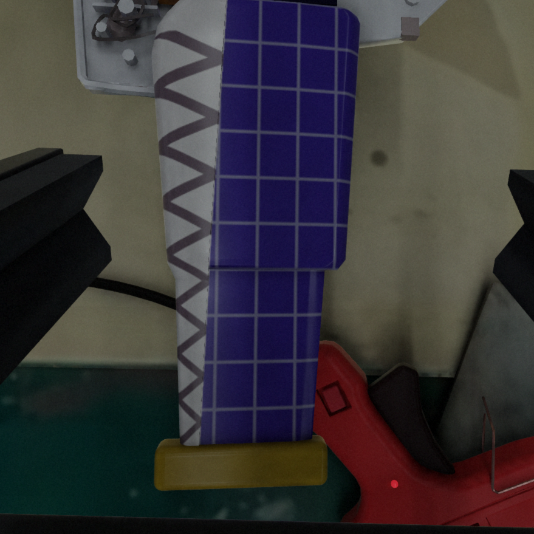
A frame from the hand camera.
fingertip move to the black glue gun cord = left: 0.075 metres, down: 0.081 metres, forward: 0.114 metres
wrist frame vert delta from the gripper axis to the spot at (287, 31) = up: 0.034 metres
horizontal and vertical fingertip correction for the spot at (459, 206) = right: 0.076 metres, down: 0.044 metres
TCP to the spot at (287, 31) along tool axis = 0.029 metres
fingertip-to-spot at (287, 31) lateral offset = left: 0.004 metres
end effector approach offset of the spot at (459, 206) = 0.138 metres
